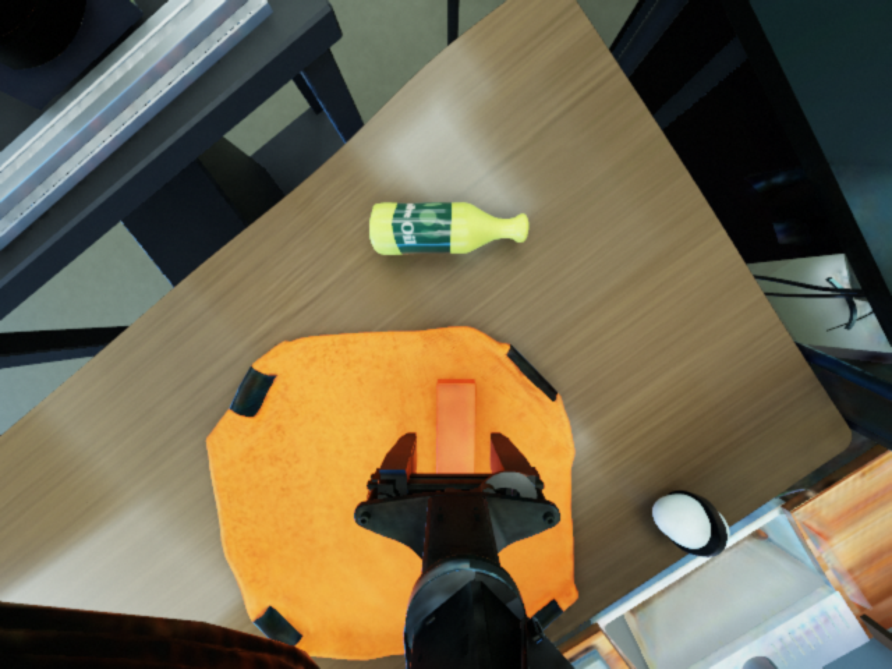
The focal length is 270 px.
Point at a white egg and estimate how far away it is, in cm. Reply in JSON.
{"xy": [698, 519], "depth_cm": 18.6}
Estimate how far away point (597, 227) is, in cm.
20.0
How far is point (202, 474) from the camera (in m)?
0.222
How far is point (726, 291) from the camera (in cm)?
20.4
